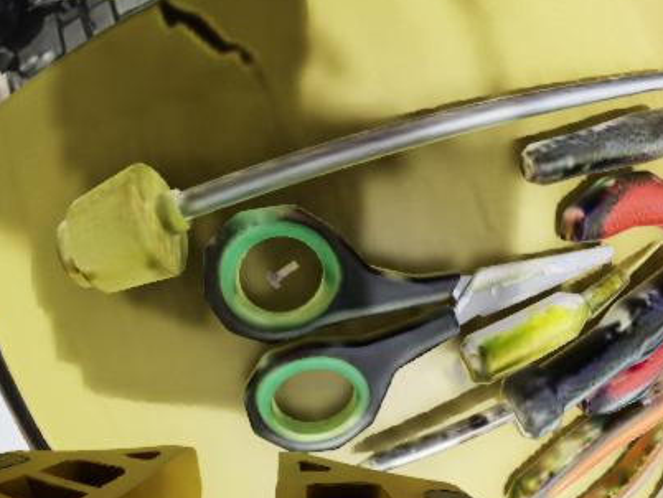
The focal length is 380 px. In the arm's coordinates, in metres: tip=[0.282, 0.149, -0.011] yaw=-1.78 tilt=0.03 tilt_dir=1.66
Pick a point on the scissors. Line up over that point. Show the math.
Scissors: at (493, 292)
Going straight down, the gripper lands at: (256, 405)
Error right in the image ≈ 0.065 m
Error up in the image ≈ 0.031 m
Image right, in the arm's axes = (cos(yaw), sin(yaw)) = (cos(-1.78), sin(-1.78)) = (-0.208, -0.978)
Image up, in the arm's axes = (-sin(yaw), cos(yaw)) = (0.978, -0.208)
Move = error right × image right + error up × image up = 0.065 × (-0.208, -0.978) + 0.031 × (0.978, -0.208) = (0.017, -0.070) m
Target = tip + move = (0.282, 0.149) + (0.017, -0.070) = (0.299, 0.079) m
Length of the move = √(0.017² + (-0.070)²) = 0.072 m
Already lined up (within 0.02 m)? 0.072 ≥ 0.02, so no
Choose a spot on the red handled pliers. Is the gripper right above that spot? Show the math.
Red handled pliers: at (594, 221)
Going straight down, the gripper lands at: (256, 405)
Error right in the image ≈ 0.095 m
Error up in the image ≈ 0.052 m
Image right, in the arm's axes = (cos(yaw), sin(yaw)) = (cos(-1.78), sin(-1.78)) = (-0.208, -0.978)
Image up, in the arm's axes = (-sin(yaw), cos(yaw)) = (0.978, -0.208)
Move = error right × image right + error up × image up = 0.095 × (-0.208, -0.978) + 0.052 × (0.978, -0.208) = (0.031, -0.104) m
Target = tip + move = (0.282, 0.149) + (0.031, -0.104) = (0.313, 0.045) m
Length of the move = √(0.031² + (-0.104)²) = 0.109 m
Lined up (within 0.02 m)? 0.109 ≥ 0.02, so no
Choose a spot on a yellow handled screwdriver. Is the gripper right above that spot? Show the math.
Yellow handled screwdriver: at (507, 340)
Going straight down, the gripper lands at: (256, 405)
Error right in the image ≈ 0.067 m
Error up in the image ≈ 0.020 m
Image right, in the arm's axes = (cos(yaw), sin(yaw)) = (cos(-1.78), sin(-1.78)) = (-0.208, -0.978)
Image up, in the arm's axes = (-sin(yaw), cos(yaw)) = (0.978, -0.208)
Move = error right × image right + error up × image up = 0.067 × (-0.208, -0.978) + 0.020 × (0.978, -0.208) = (0.006, -0.070) m
Target = tip + move = (0.282, 0.149) + (0.006, -0.070) = (0.288, 0.079) m
Length of the move = √(0.006² + (-0.070)²) = 0.070 m
Lined up (within 0.02 m)? 0.070 ≥ 0.02, so no
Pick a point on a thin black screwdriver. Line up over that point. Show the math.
Thin black screwdriver: at (632, 132)
Going straight down, the gripper lands at: (256, 405)
Error right in the image ≈ 0.109 m
Error up in the image ≈ 0.079 m
Image right, in the arm's axes = (cos(yaw), sin(yaw)) = (cos(-1.78), sin(-1.78)) = (-0.208, -0.978)
Image up, in the arm's axes = (-sin(yaw), cos(yaw)) = (0.978, -0.208)
Move = error right × image right + error up × image up = 0.109 × (-0.208, -0.978) + 0.079 × (0.978, -0.208) = (0.055, -0.123) m
Target = tip + move = (0.282, 0.149) + (0.055, -0.123) = (0.337, 0.026) m
Length of the move = √(0.055² + (-0.123)²) = 0.135 m
Already lined up (within 0.02 m)? 0.135 ≥ 0.02, so no
